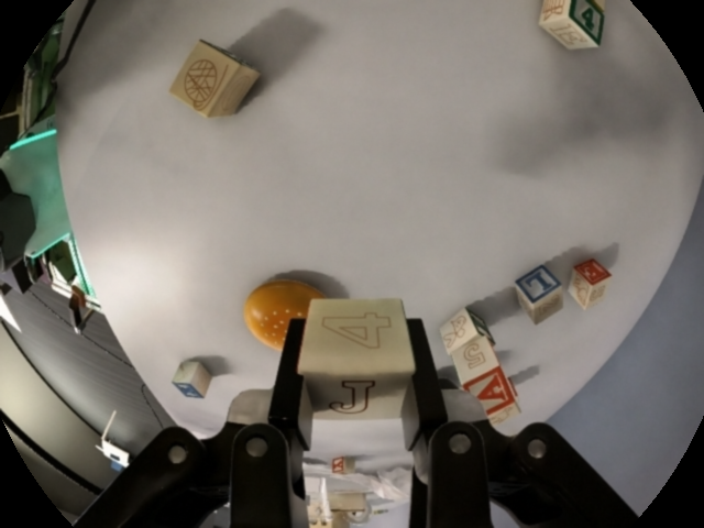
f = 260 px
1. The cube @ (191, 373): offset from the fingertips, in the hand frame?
169mm to the left / 146mm down / 71mm forward
